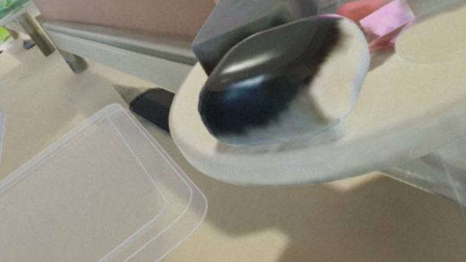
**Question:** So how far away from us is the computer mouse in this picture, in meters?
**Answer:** Relative to the camera, the computer mouse sits at a depth of 0.158 m.

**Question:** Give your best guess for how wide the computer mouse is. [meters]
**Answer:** A gripper closing on the computer mouse needs an opening of about 0.061 m.

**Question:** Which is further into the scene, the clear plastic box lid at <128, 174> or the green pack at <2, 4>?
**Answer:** Checking the clear plastic box lid at <128, 174> against the green pack at <2, 4>, the farther from the camera turns out to be the green pack.

